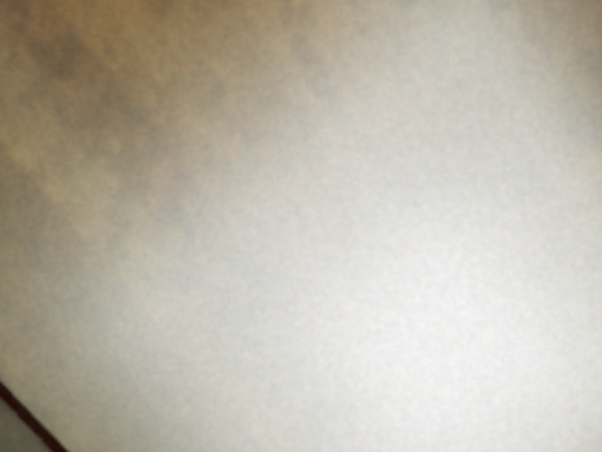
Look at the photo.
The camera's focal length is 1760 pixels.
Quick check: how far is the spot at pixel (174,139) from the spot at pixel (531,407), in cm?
14.0
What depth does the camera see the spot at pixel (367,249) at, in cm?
46.5
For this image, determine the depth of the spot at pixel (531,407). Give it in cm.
50.3
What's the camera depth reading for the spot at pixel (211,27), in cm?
43.0
